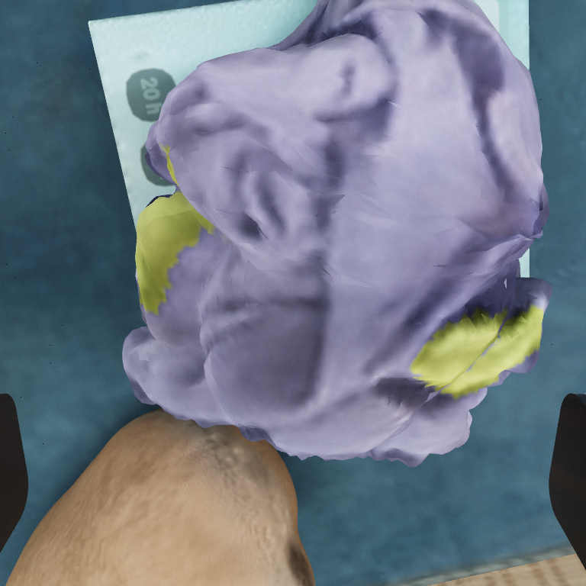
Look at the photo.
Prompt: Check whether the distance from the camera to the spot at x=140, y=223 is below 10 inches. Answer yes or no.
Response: yes

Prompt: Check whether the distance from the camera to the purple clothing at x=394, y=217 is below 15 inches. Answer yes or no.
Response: yes

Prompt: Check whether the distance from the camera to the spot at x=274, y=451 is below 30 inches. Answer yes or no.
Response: yes

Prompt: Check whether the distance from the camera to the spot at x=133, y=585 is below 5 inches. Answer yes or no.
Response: no

